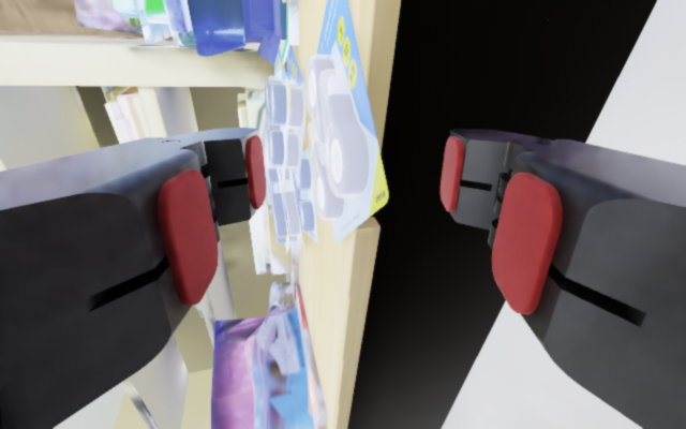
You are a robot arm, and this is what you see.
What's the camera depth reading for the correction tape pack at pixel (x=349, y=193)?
17.4 centimeters

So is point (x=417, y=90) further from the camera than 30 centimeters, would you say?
no

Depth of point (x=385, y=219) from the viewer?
26.4 centimeters

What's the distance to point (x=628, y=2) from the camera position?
21.7 centimeters

